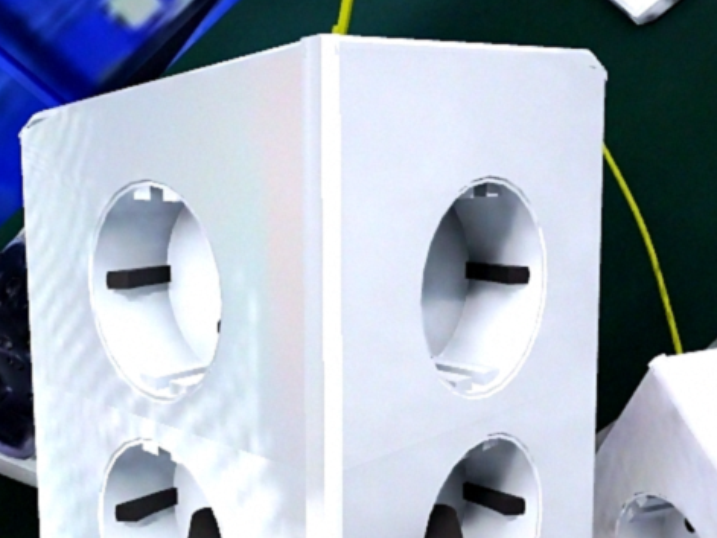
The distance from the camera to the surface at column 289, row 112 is 13.6 cm.
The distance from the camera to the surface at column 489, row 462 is 19.2 cm.
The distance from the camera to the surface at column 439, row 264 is 18.5 cm.
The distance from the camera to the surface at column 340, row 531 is 14.3 cm.
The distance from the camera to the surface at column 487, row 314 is 18.8 cm.
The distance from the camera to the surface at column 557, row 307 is 18.7 cm.
